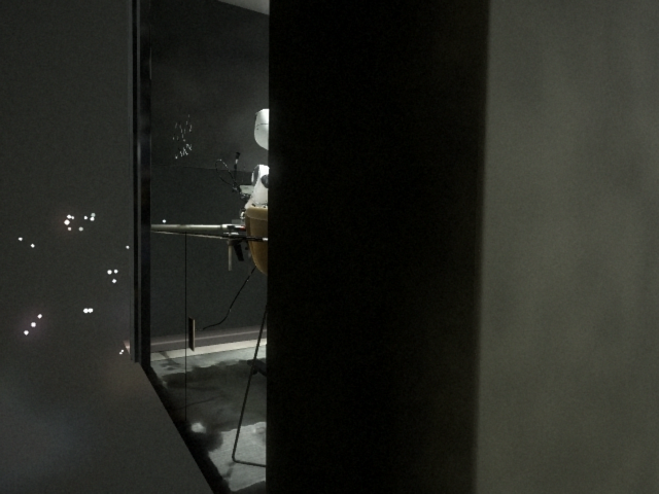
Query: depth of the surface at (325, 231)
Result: 97.2 cm
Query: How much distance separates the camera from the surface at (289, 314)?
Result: 113.0 cm
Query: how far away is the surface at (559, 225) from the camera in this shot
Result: 71.2 cm
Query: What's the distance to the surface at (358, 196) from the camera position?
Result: 86.3 cm
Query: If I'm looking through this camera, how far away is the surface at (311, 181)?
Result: 102.5 cm
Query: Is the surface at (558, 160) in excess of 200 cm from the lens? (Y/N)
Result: N
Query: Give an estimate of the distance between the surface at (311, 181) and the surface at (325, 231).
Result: 13.4 cm
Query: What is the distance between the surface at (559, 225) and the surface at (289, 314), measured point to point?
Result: 66.9 cm
